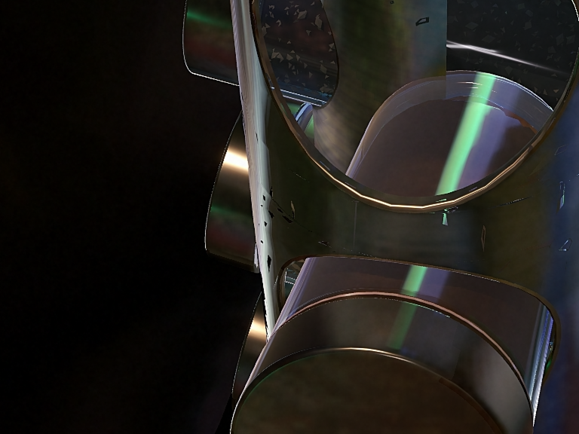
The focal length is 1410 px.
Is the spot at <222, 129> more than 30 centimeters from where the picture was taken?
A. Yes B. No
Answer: A. Yes
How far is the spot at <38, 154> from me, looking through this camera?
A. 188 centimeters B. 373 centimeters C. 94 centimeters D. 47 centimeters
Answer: D. 47 centimeters
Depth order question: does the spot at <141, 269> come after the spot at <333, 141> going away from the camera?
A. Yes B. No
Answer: A. Yes
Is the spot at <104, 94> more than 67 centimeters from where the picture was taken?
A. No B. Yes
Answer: A. No
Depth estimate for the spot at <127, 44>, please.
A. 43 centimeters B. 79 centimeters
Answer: A. 43 centimeters
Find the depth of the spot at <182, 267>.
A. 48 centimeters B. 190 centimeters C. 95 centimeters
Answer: A. 48 centimeters
